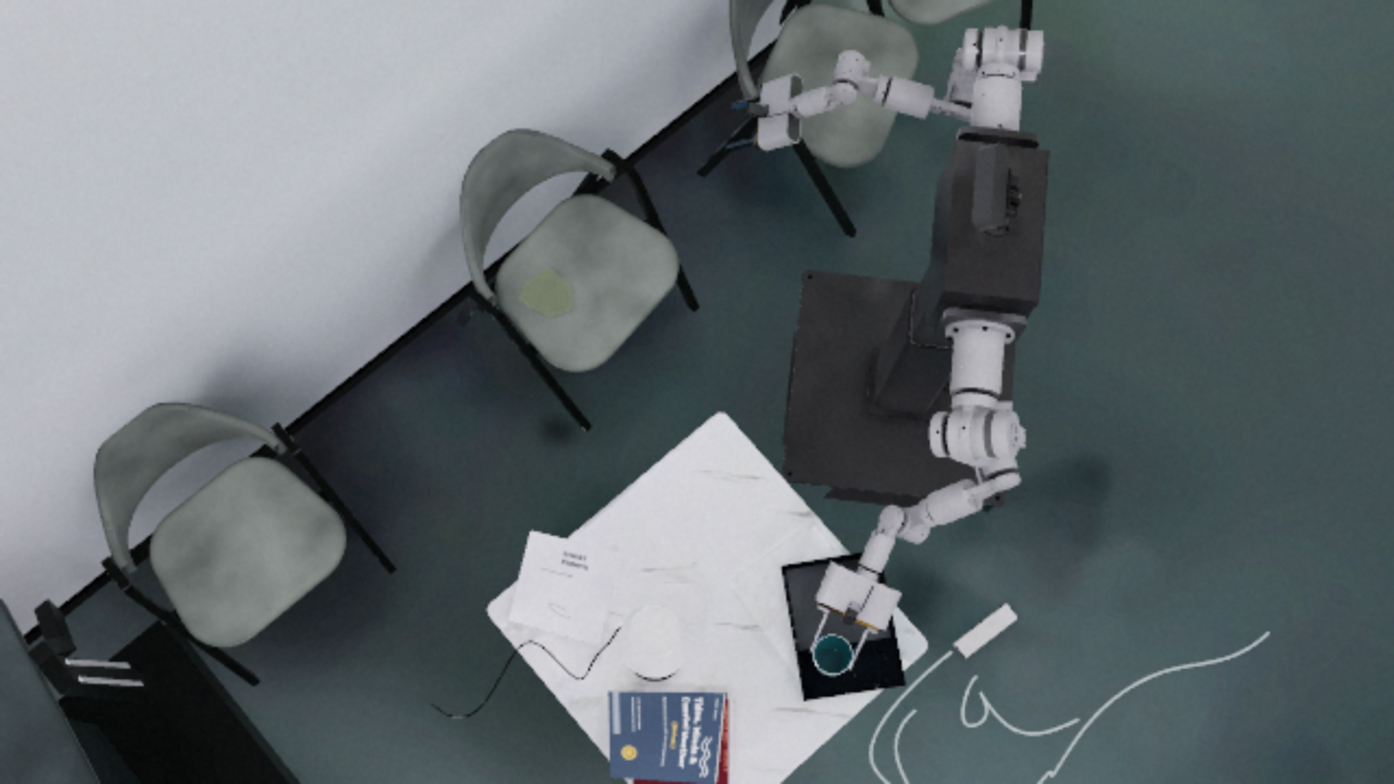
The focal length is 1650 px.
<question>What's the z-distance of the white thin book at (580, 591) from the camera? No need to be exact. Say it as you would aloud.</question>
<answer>Three hundred sixty-six centimetres.</answer>
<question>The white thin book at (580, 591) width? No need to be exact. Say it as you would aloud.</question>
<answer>Twenty-one centimetres.</answer>
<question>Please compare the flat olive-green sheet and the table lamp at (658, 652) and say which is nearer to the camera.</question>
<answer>The table lamp.</answer>
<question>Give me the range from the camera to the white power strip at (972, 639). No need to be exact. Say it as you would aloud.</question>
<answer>Four hundred thirty-six centimetres.</answer>
